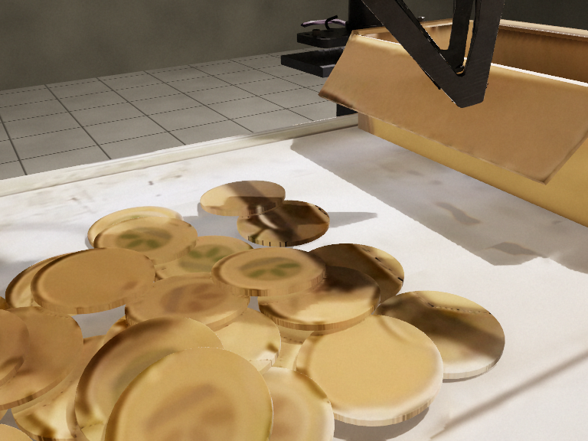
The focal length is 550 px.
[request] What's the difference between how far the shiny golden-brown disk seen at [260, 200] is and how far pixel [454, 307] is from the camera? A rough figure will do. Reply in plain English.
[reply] Looks like 10cm.
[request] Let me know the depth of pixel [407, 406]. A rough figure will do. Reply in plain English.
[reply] Looks like 19cm.
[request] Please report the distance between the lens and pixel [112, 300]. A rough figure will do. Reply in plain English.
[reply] 24cm, roughly.
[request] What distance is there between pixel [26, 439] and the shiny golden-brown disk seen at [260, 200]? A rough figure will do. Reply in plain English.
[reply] Roughly 20cm.
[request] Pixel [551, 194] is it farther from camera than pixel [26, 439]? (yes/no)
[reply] yes
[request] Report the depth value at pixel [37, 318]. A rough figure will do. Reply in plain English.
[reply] Roughly 23cm.
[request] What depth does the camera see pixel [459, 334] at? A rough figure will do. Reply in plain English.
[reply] 23cm, roughly.
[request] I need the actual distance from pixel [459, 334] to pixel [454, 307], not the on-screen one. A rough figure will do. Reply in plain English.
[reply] Just about 2cm.
